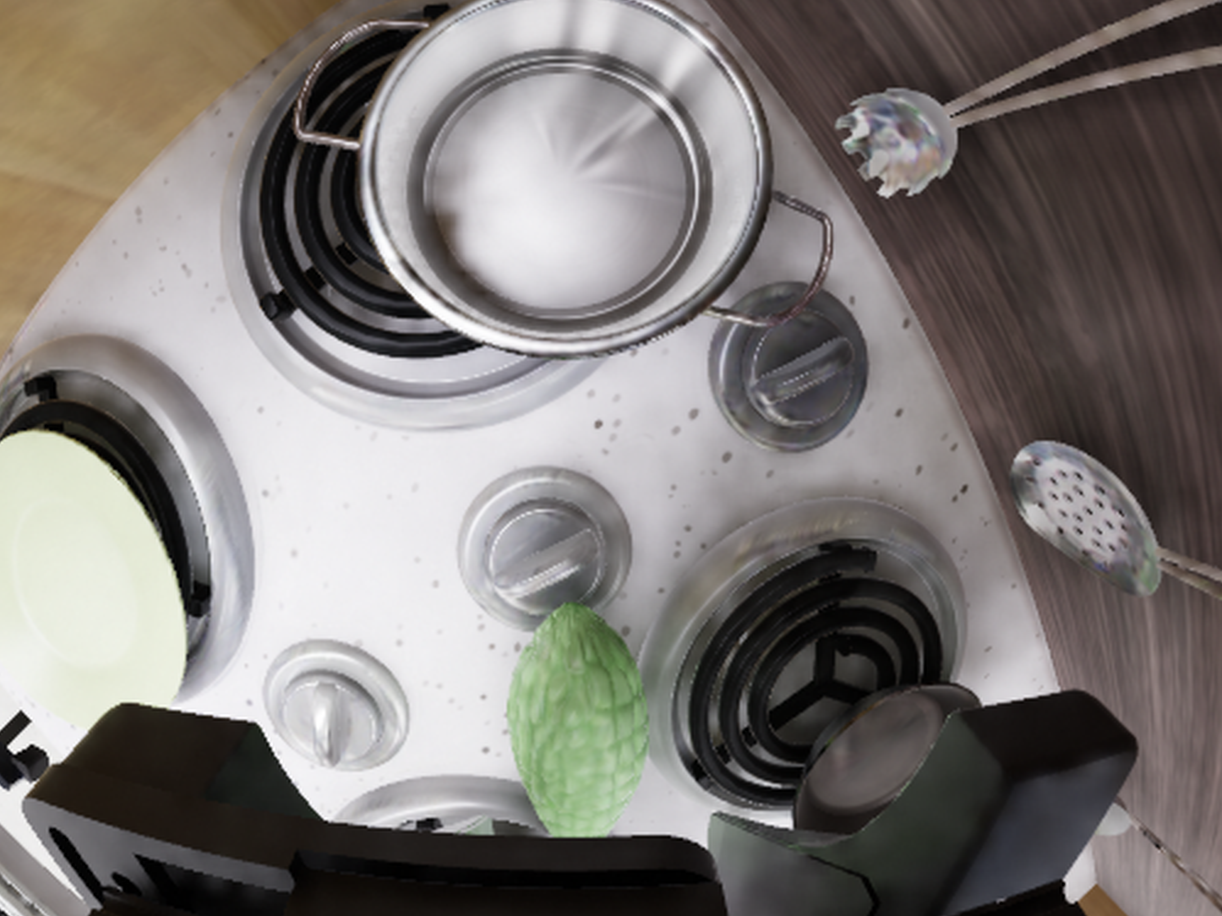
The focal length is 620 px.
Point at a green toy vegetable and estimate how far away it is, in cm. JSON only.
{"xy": [569, 748], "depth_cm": 15.5}
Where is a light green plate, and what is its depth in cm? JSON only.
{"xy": [89, 581], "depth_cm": 13.8}
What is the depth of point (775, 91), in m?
0.153
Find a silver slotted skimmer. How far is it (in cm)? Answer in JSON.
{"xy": [1130, 574], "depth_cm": 12.6}
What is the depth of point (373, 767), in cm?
18.7
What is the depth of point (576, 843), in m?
0.037
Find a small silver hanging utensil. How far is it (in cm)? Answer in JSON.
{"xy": [892, 135], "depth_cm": 11.4}
